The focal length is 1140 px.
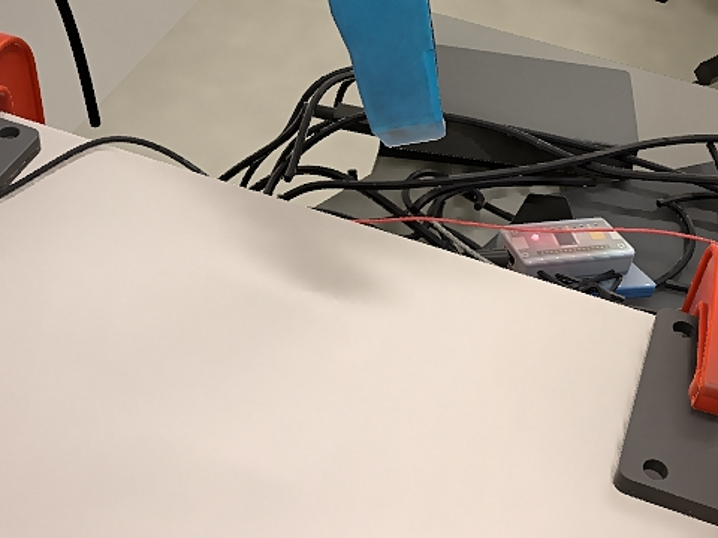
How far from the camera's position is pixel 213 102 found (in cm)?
183.9

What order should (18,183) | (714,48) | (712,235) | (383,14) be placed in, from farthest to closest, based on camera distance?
(714,48), (712,235), (18,183), (383,14)

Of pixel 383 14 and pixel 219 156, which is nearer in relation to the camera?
pixel 383 14

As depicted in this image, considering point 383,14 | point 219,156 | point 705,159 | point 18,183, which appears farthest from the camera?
point 219,156

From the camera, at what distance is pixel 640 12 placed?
2158 mm

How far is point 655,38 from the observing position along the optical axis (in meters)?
2.097

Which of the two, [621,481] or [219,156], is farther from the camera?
[219,156]

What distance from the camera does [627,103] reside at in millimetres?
689

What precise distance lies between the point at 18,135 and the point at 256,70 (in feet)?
4.531

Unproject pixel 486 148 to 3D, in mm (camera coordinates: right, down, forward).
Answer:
(75, -71, 670)

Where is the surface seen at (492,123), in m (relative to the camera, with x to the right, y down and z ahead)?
(0.077, -0.084, 0.653)

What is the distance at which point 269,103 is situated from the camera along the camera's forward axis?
184.9cm

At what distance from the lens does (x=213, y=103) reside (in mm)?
1836

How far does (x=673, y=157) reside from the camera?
0.722 meters

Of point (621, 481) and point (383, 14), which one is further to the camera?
point (621, 481)

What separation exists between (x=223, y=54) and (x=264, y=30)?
0.343 feet

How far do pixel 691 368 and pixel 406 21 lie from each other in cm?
20.0

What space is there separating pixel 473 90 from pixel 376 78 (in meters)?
0.290

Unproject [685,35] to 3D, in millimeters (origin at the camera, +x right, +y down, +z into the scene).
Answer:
(607, -435, 2114)

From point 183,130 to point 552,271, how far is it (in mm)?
1268

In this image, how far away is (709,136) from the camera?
0.662 metres

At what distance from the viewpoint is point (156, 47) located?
6.354 feet

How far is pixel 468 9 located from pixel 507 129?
1.519 metres
